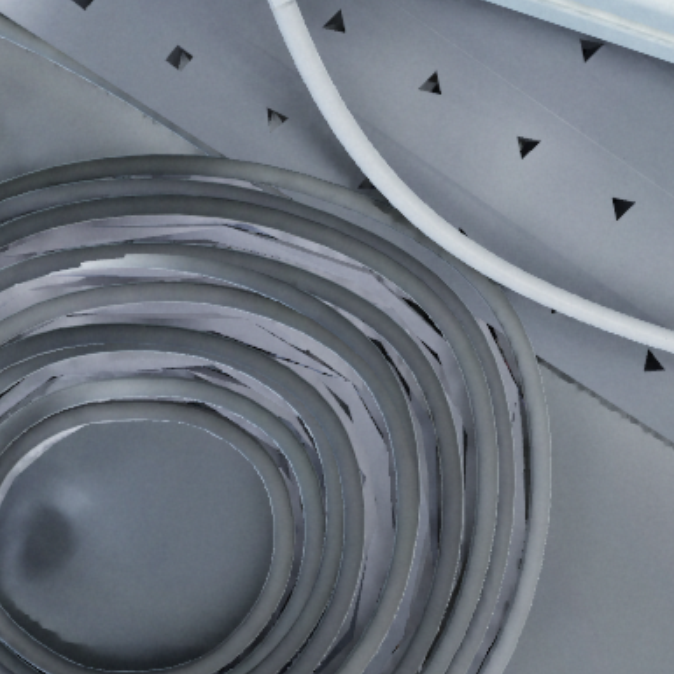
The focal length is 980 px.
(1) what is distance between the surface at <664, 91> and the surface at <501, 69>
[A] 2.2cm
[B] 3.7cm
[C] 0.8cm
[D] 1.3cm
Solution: B
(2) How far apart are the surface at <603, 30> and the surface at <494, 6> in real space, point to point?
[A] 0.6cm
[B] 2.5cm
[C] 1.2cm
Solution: B
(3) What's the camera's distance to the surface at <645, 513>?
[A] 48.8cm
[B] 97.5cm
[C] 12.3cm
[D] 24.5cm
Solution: D
